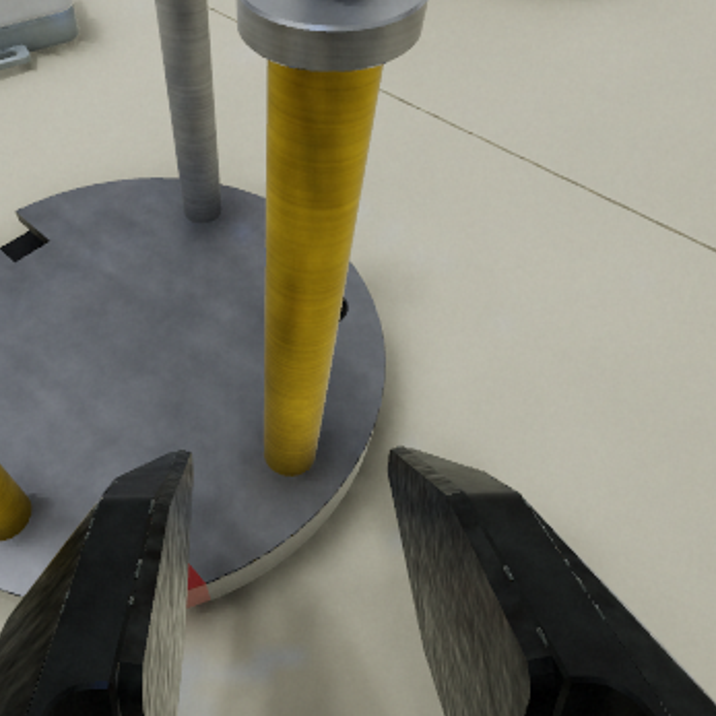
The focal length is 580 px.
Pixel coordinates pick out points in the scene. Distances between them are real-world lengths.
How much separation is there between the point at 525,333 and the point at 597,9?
215 mm

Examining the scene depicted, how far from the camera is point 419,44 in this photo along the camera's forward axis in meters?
0.280

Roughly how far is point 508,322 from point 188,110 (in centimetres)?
11.0

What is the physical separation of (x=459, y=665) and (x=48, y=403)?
10.7cm

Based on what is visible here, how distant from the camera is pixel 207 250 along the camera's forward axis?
16.7 centimetres

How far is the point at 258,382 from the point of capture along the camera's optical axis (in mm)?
143

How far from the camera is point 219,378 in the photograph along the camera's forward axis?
14.2cm

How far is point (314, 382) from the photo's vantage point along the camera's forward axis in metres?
0.101

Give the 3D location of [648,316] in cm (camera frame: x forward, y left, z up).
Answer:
(19.5, -8.3, 1.2)

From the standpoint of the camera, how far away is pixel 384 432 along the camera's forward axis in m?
0.159

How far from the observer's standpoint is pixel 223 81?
248mm

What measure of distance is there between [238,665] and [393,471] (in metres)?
0.057

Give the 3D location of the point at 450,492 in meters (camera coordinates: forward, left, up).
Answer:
(0.079, -0.011, -0.017)

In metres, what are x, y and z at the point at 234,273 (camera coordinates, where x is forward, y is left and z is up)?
(0.164, 0.037, 0.024)

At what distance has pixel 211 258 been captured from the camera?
166 mm

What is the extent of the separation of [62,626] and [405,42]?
63 mm

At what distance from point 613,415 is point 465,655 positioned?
0.378 feet

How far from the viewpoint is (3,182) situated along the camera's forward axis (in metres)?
0.196
